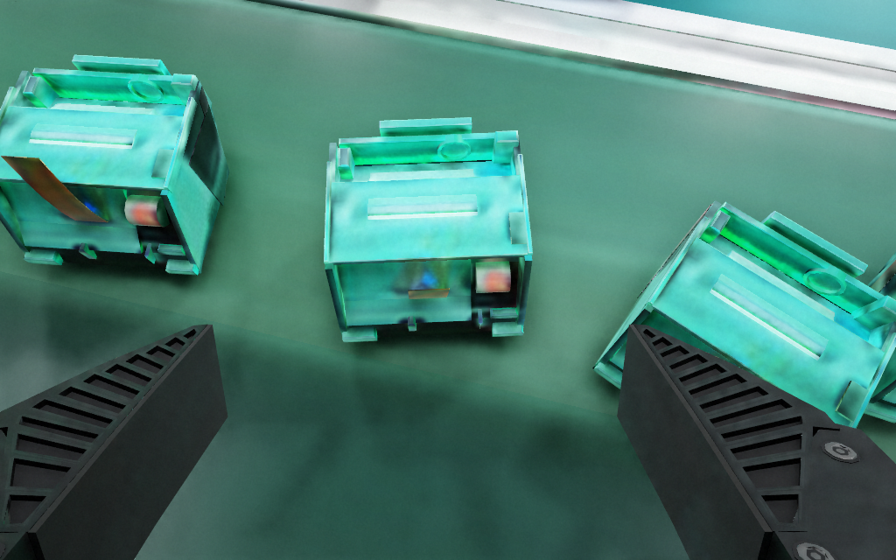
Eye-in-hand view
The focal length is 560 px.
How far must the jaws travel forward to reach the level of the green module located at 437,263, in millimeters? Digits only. 41
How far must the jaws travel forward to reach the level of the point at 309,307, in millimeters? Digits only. 66
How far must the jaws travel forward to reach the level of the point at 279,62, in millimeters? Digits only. 152
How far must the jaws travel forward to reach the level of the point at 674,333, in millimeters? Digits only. 25
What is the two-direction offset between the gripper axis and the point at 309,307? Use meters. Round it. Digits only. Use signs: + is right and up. -0.05, -0.02
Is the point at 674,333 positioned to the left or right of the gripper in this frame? right
